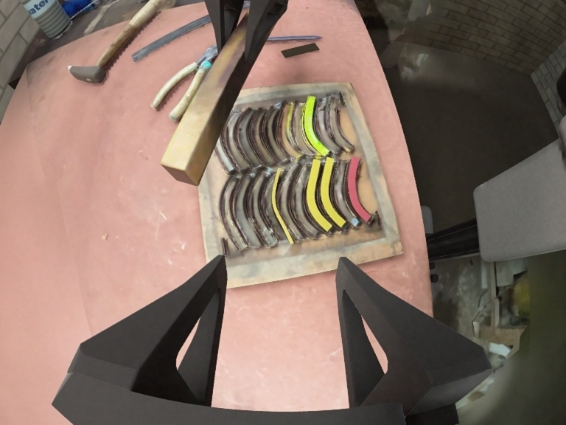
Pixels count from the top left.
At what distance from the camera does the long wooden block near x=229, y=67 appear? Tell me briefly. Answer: Looks like 22.3 cm.
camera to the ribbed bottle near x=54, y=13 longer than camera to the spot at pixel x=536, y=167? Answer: Yes
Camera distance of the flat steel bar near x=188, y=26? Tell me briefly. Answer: 39.4 cm or so.
